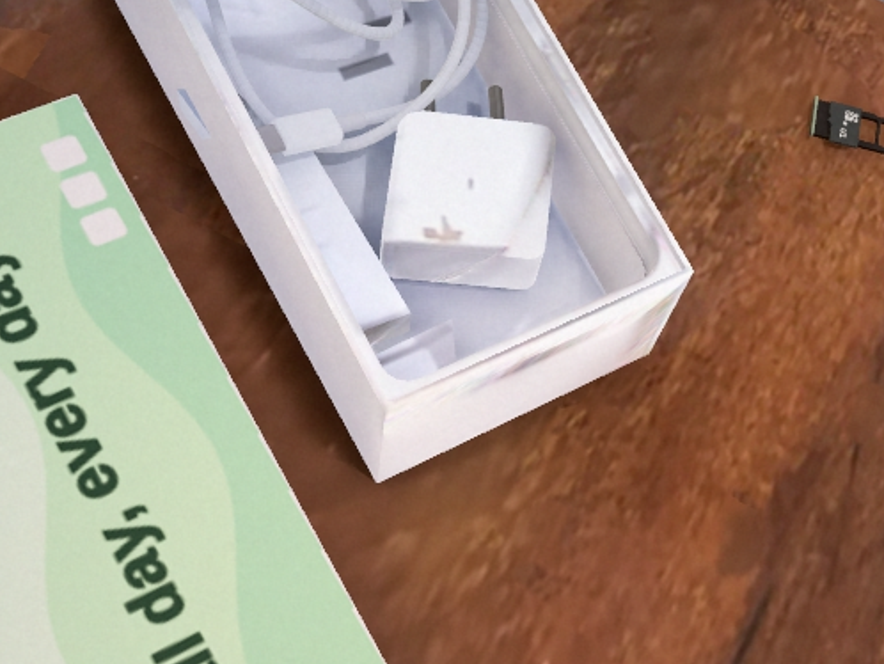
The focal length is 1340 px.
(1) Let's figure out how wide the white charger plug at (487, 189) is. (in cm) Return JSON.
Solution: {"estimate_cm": 4.4}
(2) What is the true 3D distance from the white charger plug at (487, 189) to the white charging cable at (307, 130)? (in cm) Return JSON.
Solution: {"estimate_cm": 5.0}
